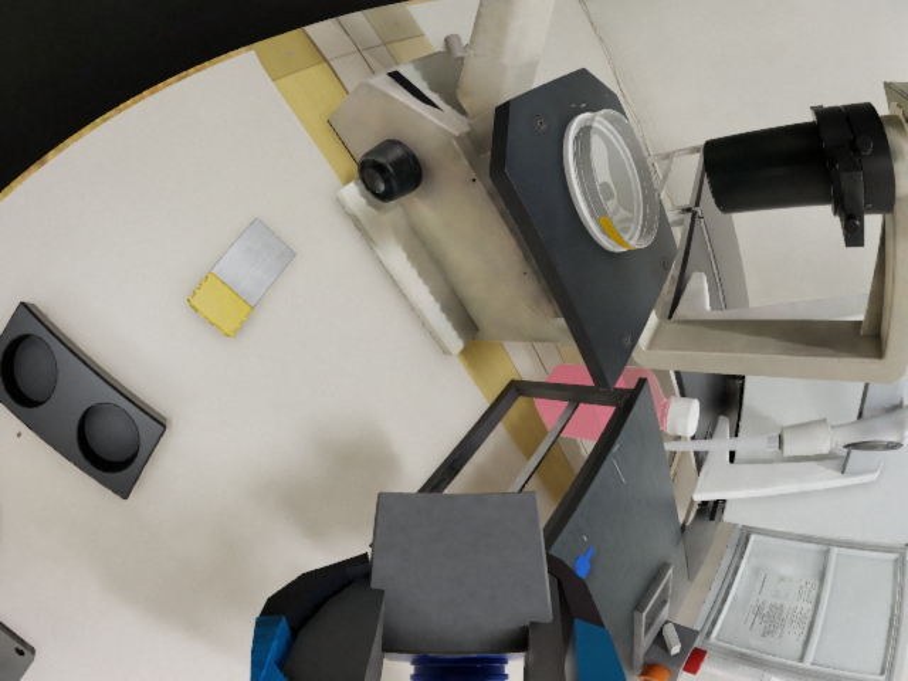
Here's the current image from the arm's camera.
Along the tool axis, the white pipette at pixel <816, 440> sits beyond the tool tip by 6 inches.
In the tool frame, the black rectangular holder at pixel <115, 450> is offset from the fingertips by 9 inches left, 2 inches up and 3 inches forward.
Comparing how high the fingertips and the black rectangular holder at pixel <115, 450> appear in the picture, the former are lower.
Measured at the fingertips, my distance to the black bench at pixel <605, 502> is 8 inches.
